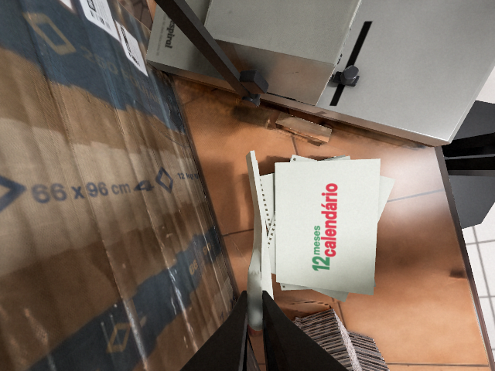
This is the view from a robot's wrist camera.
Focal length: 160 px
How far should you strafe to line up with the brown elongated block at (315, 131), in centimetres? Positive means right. 10.9
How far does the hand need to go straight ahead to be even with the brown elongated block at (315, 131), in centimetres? 17.3
